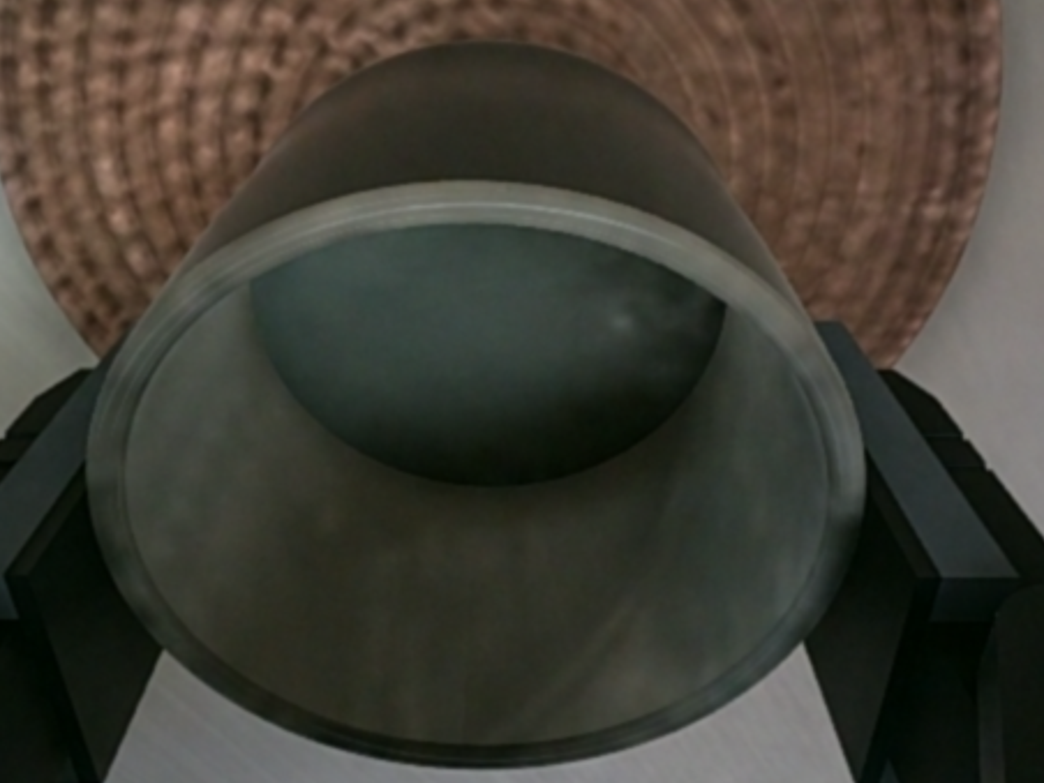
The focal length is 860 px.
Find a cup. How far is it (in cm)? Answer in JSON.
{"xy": [513, 532], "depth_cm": 10.1}
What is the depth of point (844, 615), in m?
0.068
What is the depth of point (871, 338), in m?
0.151
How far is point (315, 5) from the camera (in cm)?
12.5
